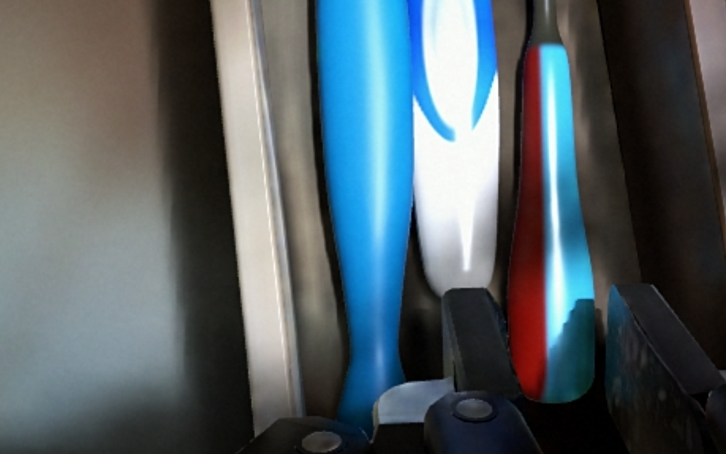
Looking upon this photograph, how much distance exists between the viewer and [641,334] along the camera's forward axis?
0.481ft

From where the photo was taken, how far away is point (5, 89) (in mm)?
195

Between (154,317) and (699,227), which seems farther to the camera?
(154,317)

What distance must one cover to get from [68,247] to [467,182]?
2.93 inches

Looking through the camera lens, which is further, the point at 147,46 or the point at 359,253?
the point at 147,46

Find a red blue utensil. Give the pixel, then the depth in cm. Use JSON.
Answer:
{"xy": [538, 287], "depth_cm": 17.5}

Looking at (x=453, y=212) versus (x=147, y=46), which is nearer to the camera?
(x=453, y=212)

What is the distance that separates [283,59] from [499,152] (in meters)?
0.042

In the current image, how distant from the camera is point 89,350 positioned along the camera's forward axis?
0.191 m

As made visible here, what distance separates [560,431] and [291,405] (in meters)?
0.055

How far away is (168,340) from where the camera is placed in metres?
0.192

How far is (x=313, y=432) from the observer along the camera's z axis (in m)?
0.120

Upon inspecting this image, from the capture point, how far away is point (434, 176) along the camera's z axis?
177 millimetres

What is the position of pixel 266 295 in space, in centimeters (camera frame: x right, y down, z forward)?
(-1.4, 1.0, 14.9)

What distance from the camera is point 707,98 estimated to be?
0.153 metres

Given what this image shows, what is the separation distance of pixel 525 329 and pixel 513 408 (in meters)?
0.053

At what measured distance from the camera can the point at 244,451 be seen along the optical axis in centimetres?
11.6

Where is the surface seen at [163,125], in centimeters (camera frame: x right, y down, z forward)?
(-3.7, -1.9, 19.5)
